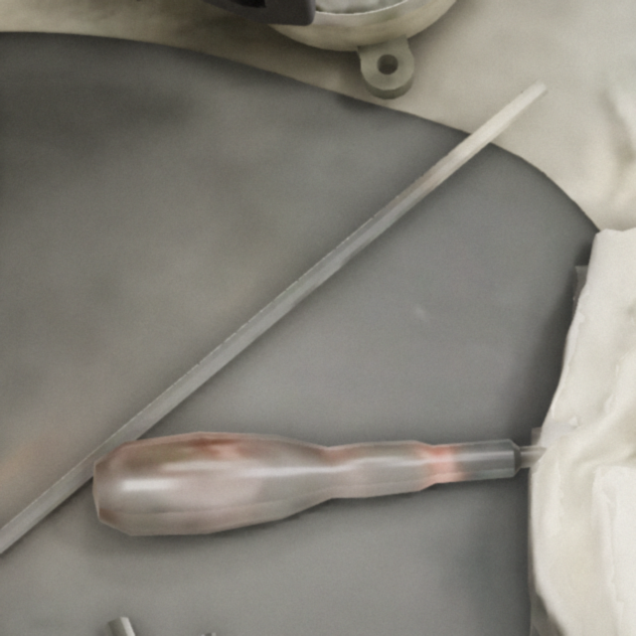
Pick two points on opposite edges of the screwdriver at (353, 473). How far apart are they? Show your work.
Physical span ≈ 10.1 cm
Endpoints: (92, 488), (533, 464)
Span in the image = √((533 - 92)² + (488 - 464)²) = 442 px
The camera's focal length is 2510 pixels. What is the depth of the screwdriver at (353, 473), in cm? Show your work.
Depth = focal length · physical span / span in the image = 2510 · 10.1 / 442 = 57.4 cm
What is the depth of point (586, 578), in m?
0.545
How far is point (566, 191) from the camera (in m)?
0.599
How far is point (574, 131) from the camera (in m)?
0.601
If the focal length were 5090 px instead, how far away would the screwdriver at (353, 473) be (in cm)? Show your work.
Depth = focal length · physical span / span in the image = 5090 · 10.1 / 442 = 116.3 cm
